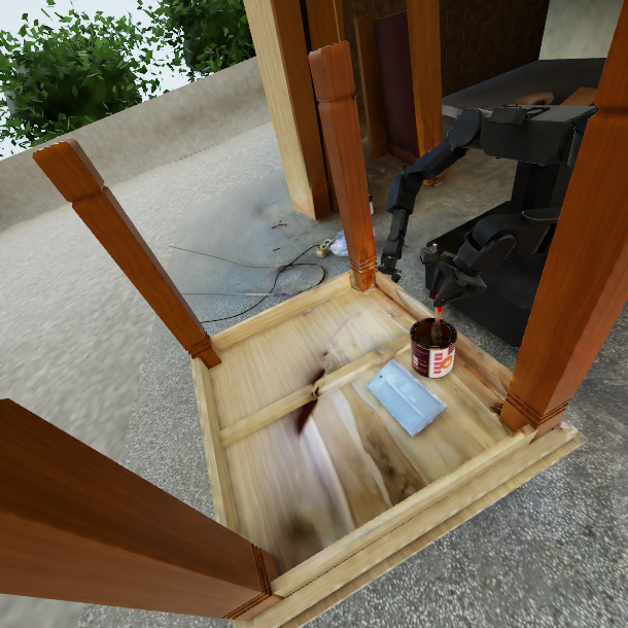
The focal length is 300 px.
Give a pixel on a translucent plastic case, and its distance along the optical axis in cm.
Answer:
(390, 387), 79.0 cm

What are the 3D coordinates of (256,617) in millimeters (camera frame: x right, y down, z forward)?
(-106, 538, 523)

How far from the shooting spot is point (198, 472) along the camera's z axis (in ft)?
3.92

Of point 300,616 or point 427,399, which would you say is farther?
point 427,399

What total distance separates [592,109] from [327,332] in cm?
94.4

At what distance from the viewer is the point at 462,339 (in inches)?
31.31

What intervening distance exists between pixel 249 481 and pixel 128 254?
62.9 centimetres

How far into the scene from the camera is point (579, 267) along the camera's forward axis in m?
0.39

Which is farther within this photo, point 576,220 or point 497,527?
point 497,527

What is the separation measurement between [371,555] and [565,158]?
3.664 ft

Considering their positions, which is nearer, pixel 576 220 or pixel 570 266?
pixel 576 220

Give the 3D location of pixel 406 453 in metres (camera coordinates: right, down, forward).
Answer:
(0.204, 0.318, 0.689)

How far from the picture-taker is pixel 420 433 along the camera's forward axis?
71.4 centimetres

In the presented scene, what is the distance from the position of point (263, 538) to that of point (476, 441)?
1.665 feet

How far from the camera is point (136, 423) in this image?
1.45m

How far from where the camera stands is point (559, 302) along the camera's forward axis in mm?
432

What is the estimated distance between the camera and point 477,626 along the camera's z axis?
0.75 meters

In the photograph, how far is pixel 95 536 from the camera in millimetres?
216

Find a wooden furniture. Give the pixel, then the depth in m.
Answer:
(416, 80), 1.854 m

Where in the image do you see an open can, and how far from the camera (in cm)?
[433, 364], 77.0 cm
